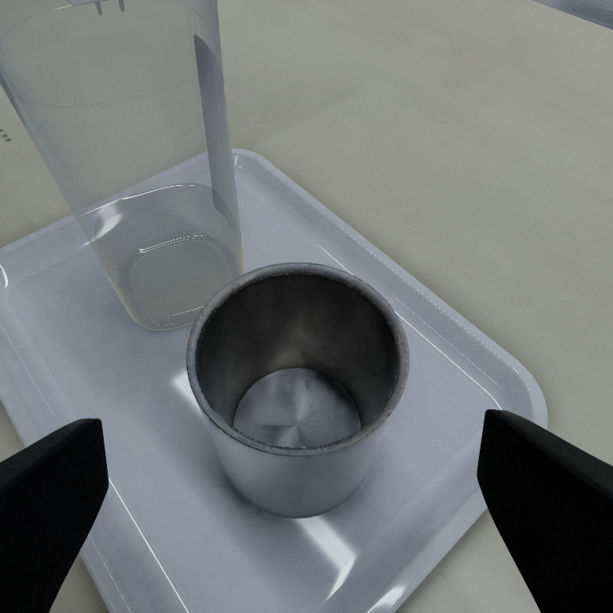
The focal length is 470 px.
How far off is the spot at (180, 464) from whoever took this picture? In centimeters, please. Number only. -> 20.3
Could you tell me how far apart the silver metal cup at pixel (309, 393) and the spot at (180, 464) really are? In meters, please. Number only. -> 0.064
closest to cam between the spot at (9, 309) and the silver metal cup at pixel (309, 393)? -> silver metal cup at pixel (309, 393)
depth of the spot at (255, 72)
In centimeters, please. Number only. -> 39.9
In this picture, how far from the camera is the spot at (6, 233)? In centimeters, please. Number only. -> 28.4
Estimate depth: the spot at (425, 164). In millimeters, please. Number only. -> 331
